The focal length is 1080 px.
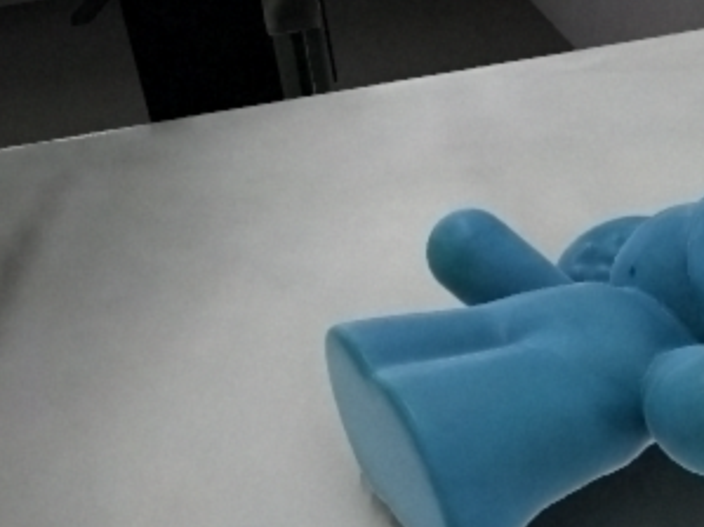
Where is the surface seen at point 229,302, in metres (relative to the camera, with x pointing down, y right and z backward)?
(0.009, -0.027, -0.241)

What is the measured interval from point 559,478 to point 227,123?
25.6 centimetres

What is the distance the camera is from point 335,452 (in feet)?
0.592

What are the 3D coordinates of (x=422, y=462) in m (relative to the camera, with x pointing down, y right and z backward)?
(0.024, 0.009, -0.131)

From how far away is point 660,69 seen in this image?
34.7 cm

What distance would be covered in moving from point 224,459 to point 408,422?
61 millimetres

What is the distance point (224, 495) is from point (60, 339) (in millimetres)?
80

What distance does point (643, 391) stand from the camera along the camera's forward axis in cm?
13.9

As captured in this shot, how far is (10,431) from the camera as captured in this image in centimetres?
20.5

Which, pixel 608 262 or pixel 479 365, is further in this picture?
pixel 608 262

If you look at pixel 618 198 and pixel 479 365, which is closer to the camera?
pixel 479 365

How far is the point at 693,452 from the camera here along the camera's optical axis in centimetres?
12.2

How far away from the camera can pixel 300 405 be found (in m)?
0.196

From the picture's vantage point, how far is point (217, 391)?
0.206 metres

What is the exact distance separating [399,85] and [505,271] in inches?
8.55

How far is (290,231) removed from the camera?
273 mm

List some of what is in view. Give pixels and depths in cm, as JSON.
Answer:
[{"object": "blue toy", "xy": [688, 368], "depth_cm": 12.5}]

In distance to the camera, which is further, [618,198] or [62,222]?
[62,222]
